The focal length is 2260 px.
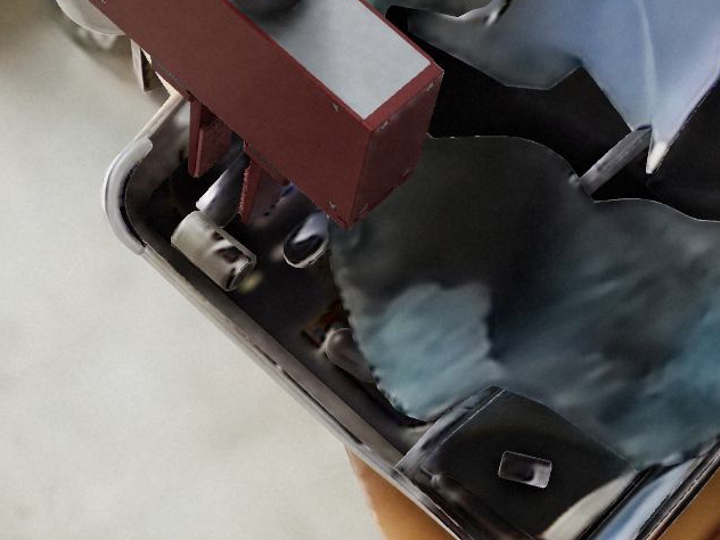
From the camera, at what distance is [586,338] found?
3.453ft

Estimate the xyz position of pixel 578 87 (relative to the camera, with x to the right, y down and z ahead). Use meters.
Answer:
(0.108, -0.090, 1.114)

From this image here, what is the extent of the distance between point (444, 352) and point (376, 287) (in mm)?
47

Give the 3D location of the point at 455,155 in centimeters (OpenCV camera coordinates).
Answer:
(4.5, -5.4, 106.7)

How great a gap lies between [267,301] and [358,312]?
5.0 centimetres

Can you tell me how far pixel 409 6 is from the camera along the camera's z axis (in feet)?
3.49

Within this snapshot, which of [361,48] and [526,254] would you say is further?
[526,254]

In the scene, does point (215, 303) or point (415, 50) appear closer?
point (415, 50)

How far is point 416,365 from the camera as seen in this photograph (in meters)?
1.03

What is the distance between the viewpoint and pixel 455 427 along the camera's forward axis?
104.9cm

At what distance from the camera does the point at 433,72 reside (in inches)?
35.61

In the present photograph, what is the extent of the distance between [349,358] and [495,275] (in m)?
0.08

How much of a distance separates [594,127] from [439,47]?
96 millimetres

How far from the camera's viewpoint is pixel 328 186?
0.94m

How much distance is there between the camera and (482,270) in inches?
41.99

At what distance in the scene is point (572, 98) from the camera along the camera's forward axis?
111.3 cm

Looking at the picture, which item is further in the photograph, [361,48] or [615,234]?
[615,234]
